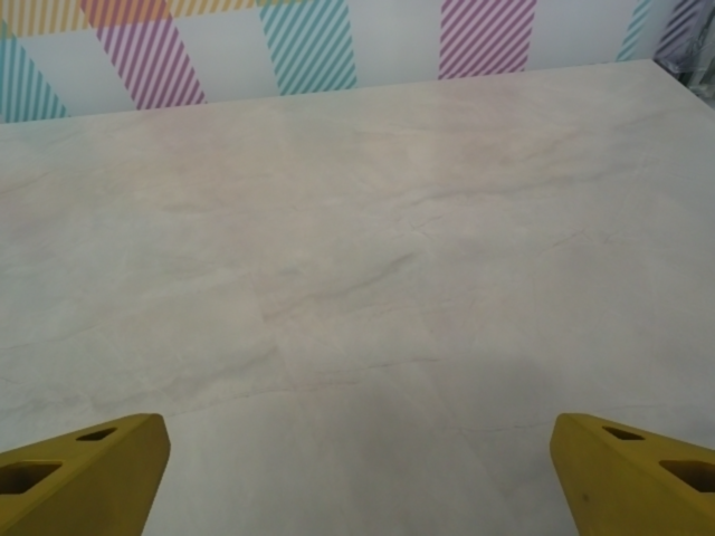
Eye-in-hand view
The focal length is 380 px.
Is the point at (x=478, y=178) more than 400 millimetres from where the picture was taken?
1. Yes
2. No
2.
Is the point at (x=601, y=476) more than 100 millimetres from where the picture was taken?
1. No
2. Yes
1.
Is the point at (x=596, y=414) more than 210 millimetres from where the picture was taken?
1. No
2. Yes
1.
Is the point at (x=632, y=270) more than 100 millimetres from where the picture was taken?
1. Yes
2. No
1.
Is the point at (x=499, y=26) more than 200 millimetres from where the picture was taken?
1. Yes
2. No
1.
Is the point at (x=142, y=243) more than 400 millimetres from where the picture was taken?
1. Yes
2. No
2.
